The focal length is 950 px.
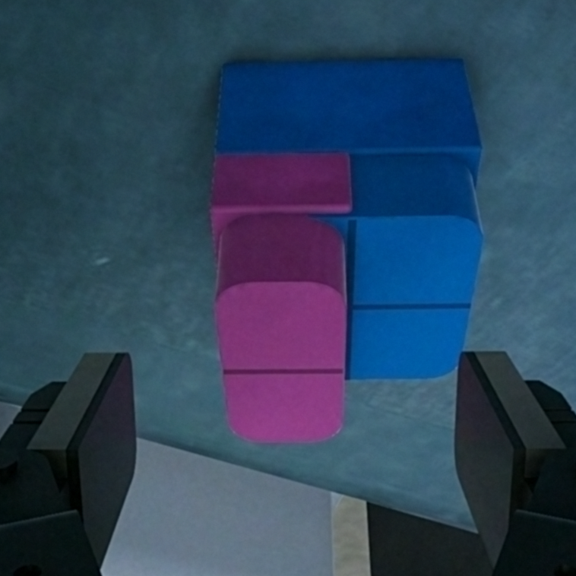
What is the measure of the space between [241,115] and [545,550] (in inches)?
6.32

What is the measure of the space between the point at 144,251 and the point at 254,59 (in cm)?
8.0

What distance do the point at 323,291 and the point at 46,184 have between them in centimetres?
11.7

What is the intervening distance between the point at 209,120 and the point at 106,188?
4.0 centimetres

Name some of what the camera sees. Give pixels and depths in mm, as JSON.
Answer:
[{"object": "blue block", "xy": [434, 219], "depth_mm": 206}, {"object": "pink block", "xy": [287, 352], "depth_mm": 210}]

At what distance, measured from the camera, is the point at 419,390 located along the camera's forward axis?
0.352 meters

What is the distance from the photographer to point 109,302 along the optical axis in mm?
315

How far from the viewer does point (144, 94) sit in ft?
0.829

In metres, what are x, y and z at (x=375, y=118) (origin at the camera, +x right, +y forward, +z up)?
(0.021, 0.226, 0.041)

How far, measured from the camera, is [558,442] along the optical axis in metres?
0.120

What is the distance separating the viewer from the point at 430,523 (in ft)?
2.054

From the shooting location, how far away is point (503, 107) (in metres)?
0.256

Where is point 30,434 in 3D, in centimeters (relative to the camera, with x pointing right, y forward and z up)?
(-3.6, 13.2, -2.0)

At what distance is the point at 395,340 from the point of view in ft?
0.779

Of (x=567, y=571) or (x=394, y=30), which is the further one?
(x=394, y=30)

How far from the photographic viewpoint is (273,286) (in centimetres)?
19.4

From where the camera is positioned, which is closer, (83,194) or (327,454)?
(83,194)

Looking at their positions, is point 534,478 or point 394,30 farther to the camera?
point 394,30
